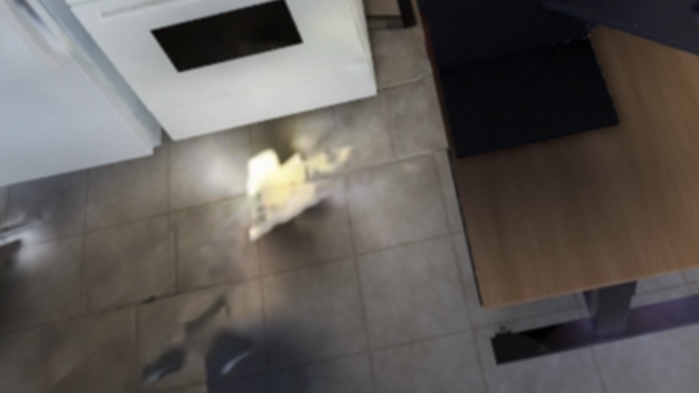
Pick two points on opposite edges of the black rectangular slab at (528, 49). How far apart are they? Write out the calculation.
Actual span: about 36.7 cm
Endpoints: (437, 69), (588, 37)
Apparent span = sqrt((588 - 437)^2 + (69 - 37)^2) = 154 px
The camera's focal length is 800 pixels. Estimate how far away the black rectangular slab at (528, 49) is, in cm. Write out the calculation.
Depth = focal length * actual span / apparent span = 800 * 36.7 / 154 = 190.6 cm
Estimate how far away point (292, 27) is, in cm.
245.9
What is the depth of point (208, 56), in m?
2.519
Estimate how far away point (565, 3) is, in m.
1.814
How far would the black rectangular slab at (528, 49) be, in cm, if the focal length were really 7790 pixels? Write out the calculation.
Depth = focal length * actual span / apparent span = 7790 * 36.7 / 154 = 1856.4 cm
